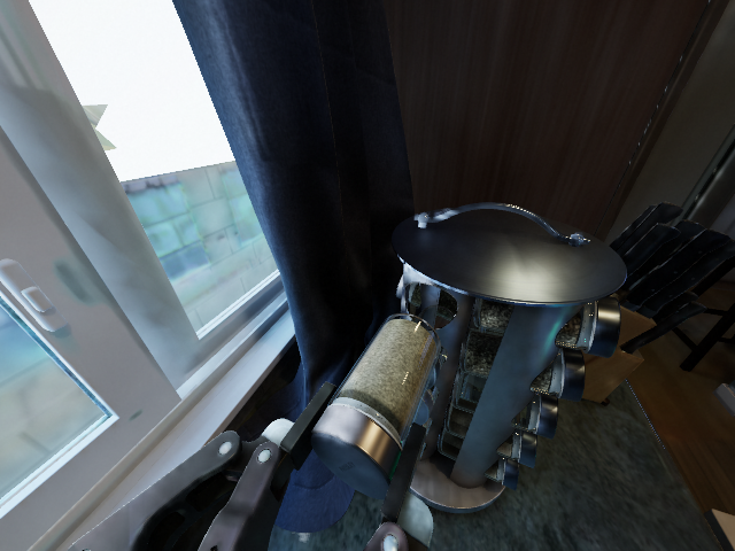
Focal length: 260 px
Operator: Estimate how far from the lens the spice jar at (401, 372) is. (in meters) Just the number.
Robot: 0.135
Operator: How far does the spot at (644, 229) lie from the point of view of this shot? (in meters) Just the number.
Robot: 0.326
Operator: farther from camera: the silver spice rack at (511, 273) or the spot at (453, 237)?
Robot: spot at (453, 237)
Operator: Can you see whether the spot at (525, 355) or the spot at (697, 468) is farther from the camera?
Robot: spot at (697, 468)
